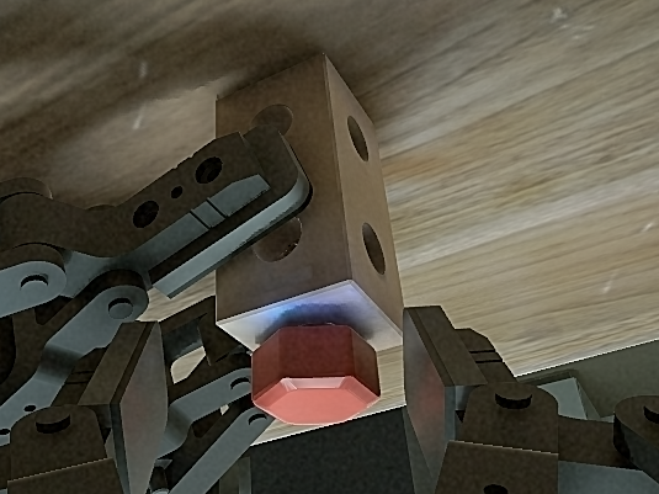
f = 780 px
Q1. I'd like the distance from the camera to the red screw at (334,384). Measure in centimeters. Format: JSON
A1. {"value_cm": 14.4}

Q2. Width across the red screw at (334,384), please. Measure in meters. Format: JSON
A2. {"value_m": 0.025}

